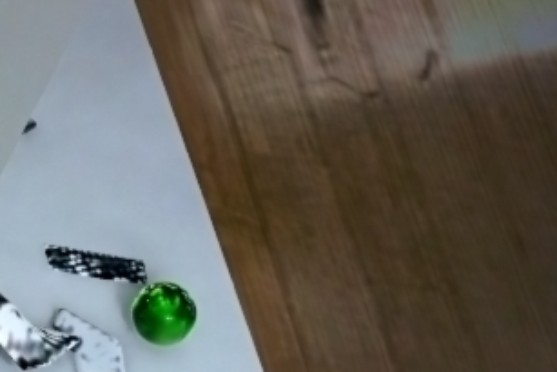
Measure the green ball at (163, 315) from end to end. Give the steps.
Actual size ≈ 6.4 cm
Opposite edges: (163, 281), (163, 346)
Apparent size = 346 − 281 = 65 px
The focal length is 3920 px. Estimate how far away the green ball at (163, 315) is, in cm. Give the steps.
Distance = focal length × actual size / apparent size = 3920 × 6.4 / 65 = 386.0 cm
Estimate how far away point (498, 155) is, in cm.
567.7
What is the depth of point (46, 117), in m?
4.101
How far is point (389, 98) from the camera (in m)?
5.684
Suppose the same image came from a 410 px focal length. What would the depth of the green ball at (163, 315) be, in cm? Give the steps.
Distance = focal length × actual size / apparent size = 410 × 6.4 / 65 = 40.4 cm
